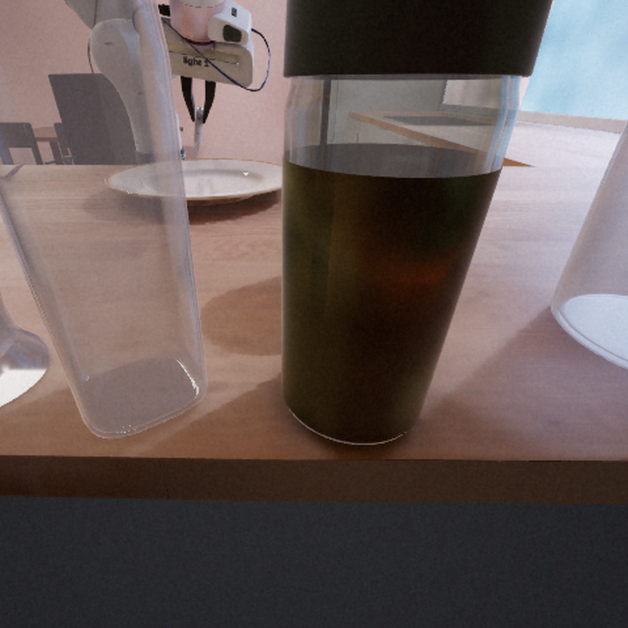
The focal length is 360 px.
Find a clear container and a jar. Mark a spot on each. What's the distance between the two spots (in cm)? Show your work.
Clear container: at (85, 258), depth ≈ 10.8 cm
Jar: at (408, 168), depth ≈ 9.0 cm
Gap in the image plane ≈ 9.2 cm
Depth gap = 10.8 − 9.0 = 1.8 cm
Total distance = √(gap in the image plane² + depth gap²) = √(9.2² + 1.8²) = 9.4 cm
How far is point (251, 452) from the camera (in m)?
0.147
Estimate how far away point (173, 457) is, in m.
0.145
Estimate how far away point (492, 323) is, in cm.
22.8
